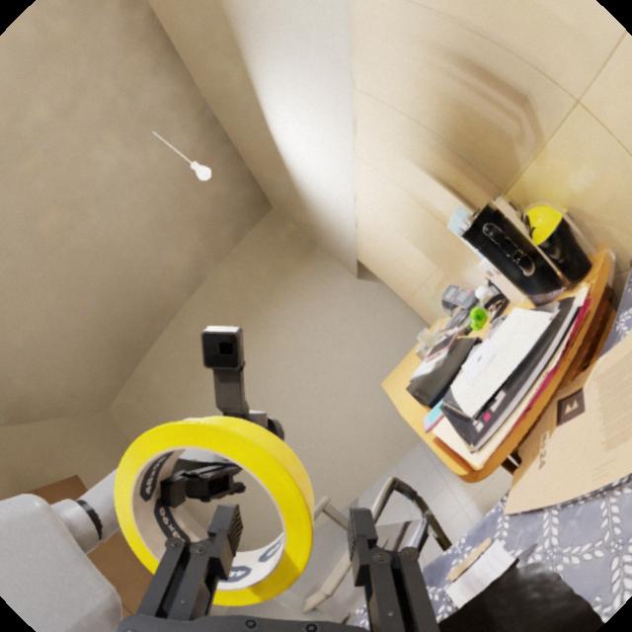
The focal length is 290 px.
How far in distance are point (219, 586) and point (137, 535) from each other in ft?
0.17

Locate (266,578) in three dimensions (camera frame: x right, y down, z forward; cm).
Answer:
(-2.4, 12.6, 9.8)

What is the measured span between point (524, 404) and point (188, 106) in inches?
76.71

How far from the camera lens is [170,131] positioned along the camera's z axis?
1.33 metres

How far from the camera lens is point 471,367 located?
497 millimetres

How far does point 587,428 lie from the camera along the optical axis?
0.23 metres

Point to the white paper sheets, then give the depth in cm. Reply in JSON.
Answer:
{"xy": [509, 333], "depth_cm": 44.8}

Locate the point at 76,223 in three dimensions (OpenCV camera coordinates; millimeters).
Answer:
(-1404, -541, 1239)

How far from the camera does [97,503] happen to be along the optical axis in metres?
0.33

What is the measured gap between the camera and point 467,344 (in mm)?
692

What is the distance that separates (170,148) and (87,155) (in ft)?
1.77

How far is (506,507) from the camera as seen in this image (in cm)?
26.4

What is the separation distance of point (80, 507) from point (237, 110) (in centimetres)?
162.3

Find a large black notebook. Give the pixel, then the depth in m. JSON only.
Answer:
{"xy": [493, 417], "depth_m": 0.355}

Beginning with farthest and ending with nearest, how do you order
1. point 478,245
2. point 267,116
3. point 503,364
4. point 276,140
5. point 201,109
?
point 201,109
point 276,140
point 267,116
point 478,245
point 503,364

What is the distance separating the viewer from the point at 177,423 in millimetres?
120

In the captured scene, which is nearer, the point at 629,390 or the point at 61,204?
the point at 629,390

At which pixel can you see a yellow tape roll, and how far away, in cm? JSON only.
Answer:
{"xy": [269, 462], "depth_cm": 11.6}

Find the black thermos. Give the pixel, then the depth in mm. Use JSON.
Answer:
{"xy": [531, 271], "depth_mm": 418}

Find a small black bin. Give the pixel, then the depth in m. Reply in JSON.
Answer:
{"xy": [571, 251], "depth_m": 0.378}

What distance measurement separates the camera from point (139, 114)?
1.08 meters

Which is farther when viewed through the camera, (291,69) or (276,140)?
(276,140)
